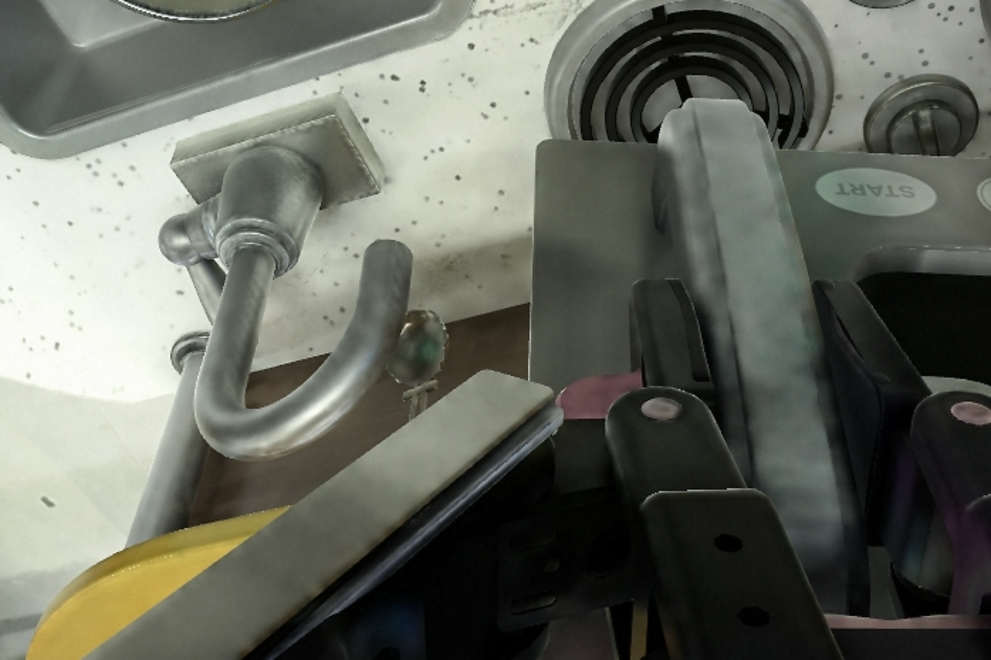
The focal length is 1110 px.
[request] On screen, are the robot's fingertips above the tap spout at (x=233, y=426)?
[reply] Yes
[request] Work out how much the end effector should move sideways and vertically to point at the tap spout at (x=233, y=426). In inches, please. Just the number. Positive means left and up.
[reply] (5.6, -5.3)
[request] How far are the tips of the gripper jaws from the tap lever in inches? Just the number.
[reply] 15.9
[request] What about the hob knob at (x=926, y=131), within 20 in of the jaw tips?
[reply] Yes
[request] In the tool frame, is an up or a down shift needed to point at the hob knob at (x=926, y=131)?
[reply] down
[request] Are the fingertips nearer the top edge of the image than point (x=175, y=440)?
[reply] Yes
